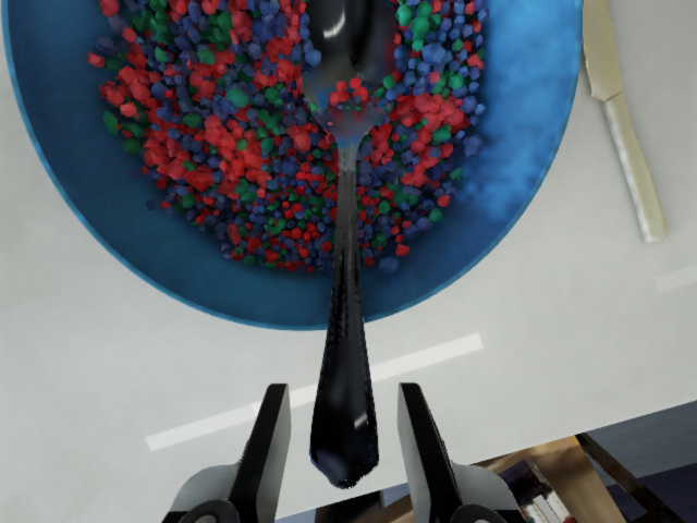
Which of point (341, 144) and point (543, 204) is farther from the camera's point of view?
point (543, 204)

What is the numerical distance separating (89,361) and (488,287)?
0.240m

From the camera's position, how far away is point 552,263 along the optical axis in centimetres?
16.7

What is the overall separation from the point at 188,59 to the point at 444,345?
0.618 feet

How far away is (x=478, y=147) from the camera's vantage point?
0.385 feet

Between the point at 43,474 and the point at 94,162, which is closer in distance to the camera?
the point at 94,162

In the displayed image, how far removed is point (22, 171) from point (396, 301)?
209 mm

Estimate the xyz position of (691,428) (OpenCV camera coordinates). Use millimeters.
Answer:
(1357, 662, 1164)

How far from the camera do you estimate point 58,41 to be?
0.099 m

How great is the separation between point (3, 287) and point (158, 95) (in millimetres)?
154

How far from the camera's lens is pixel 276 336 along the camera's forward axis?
17.4 centimetres

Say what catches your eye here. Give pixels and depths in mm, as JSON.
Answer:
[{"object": "spoon", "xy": [347, 24], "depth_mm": 126}, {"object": "knife", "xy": [611, 85], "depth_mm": 149}, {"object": "blue bowl", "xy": [88, 170], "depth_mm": 104}]

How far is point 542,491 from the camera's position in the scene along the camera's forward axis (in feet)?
0.995

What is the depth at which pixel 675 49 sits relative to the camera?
0.149 m

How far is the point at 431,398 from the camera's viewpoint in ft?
0.595

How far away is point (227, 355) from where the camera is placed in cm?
17.6

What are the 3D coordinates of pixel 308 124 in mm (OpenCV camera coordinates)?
(-17, -60, 129)

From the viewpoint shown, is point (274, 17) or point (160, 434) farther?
point (160, 434)
